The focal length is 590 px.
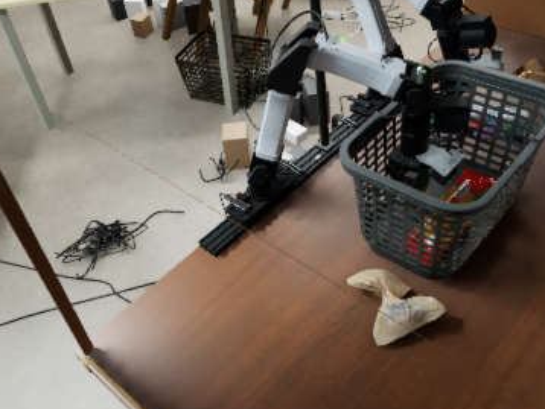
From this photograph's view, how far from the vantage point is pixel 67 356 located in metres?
2.092

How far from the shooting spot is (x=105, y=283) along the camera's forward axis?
2312 millimetres

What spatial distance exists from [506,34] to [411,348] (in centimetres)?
121.8

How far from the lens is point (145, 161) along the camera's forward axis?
9.331 ft

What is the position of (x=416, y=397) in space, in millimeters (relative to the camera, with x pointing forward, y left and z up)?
(1113, -262, -356)

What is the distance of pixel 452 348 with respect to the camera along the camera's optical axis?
1179 millimetres

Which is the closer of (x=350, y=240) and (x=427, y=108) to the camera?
(x=427, y=108)

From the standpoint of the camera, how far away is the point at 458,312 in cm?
123.7

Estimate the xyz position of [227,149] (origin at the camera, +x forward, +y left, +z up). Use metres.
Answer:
(2.652, 0.204, 0.245)

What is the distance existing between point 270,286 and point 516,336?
0.498 meters

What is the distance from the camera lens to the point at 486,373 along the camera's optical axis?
1.138m

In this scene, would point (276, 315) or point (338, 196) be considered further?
point (338, 196)

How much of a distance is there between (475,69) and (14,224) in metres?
1.015

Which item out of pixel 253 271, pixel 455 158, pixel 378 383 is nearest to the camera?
pixel 378 383

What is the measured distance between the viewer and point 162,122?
306.3 cm

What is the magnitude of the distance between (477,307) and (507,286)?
8.7 centimetres

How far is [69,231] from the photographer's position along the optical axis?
254.7cm

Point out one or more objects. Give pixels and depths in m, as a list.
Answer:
- grey plastic basket [375,225]: 1.269 m
